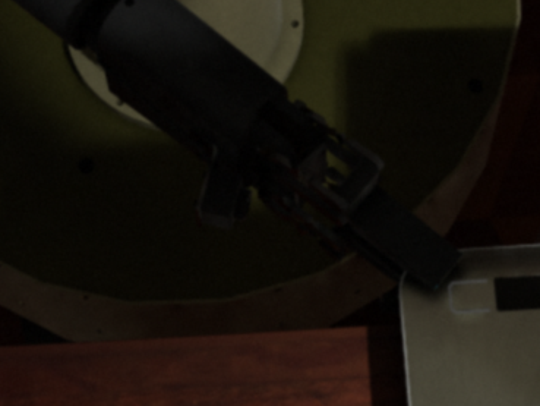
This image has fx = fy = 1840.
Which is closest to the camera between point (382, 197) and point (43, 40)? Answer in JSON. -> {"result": "point (382, 197)"}
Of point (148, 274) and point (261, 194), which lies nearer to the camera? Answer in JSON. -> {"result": "point (261, 194)"}
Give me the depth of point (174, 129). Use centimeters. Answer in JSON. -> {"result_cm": 99.0}
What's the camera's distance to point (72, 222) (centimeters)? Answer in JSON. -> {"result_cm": 144.4}
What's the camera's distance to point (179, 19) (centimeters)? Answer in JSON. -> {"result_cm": 94.2}
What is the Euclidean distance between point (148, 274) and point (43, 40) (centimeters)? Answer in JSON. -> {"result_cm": 21.8}
